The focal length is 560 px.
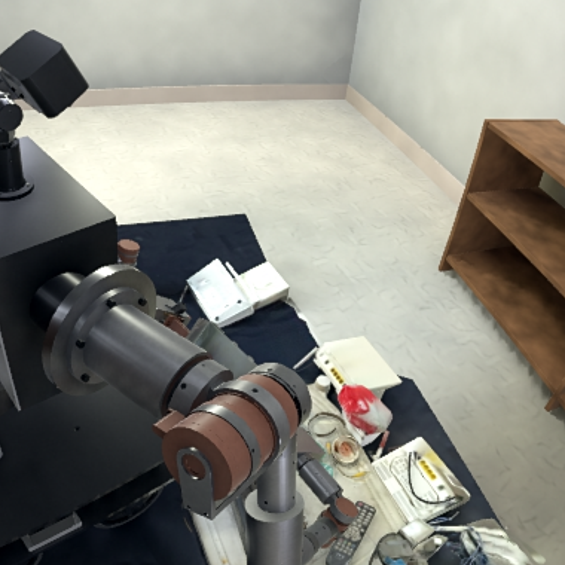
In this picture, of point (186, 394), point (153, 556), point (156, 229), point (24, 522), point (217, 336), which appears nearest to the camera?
point (186, 394)

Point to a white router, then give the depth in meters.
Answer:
(394,475), 1.357 meters

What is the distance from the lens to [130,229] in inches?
81.39

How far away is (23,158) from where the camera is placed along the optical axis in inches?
29.67

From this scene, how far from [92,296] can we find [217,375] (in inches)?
6.44

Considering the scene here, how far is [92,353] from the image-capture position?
1.977ft

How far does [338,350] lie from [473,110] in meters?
1.362

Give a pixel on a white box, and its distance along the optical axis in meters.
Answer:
[263,278], 1.864 meters

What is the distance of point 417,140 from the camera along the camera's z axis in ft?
9.146

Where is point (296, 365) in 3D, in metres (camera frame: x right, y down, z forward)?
(0.044, 0.238, 1.624)

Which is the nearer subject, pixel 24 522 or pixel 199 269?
pixel 24 522

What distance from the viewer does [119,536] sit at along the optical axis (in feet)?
3.827

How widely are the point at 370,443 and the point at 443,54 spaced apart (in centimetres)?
184.0

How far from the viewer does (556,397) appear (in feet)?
5.188

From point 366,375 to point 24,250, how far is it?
112.5 centimetres

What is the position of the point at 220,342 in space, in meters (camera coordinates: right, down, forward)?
(-0.141, 0.141, 1.309)

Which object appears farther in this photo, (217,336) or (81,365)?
(217,336)

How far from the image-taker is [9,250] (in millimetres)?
590

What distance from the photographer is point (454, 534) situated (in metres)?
1.285
